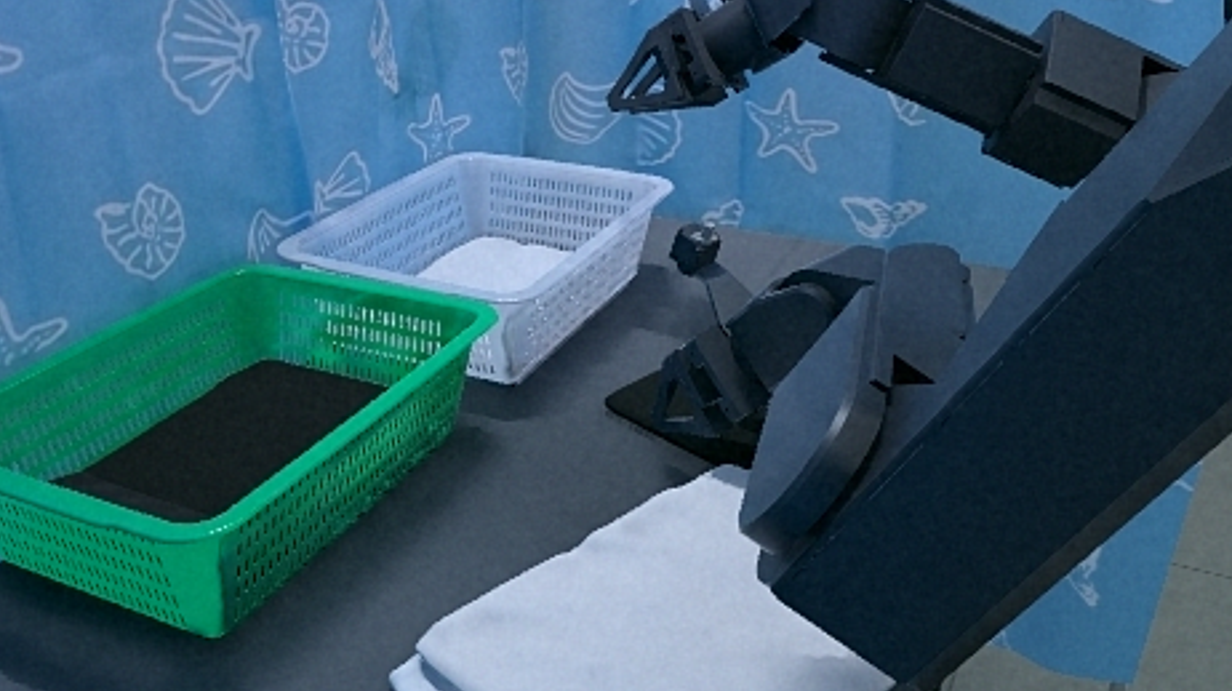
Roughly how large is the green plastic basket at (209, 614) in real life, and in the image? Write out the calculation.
Real size ≈ 37.8 cm
Opposite edges: (8, 560), (498, 318)
Size in pixels = sqrt((498 - 8)^2 + (560 - 318)^2) = 547 px
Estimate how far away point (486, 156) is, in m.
1.218
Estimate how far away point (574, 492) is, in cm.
82.8
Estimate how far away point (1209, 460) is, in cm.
217.9
